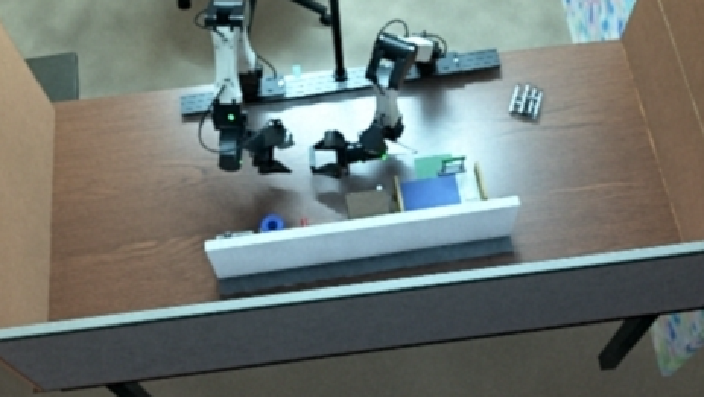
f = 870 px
The camera sees the toy room wall seen at (326, 259) at a depth of two hundred twenty-six centimetres.
The camera is separated from point (196, 221) by two hundred thirty-six centimetres.
From the lens, point (70, 248) is about two hundred thirty-four centimetres away.
The distance from the camera to point (534, 198) is two hundred thirty-six centimetres.
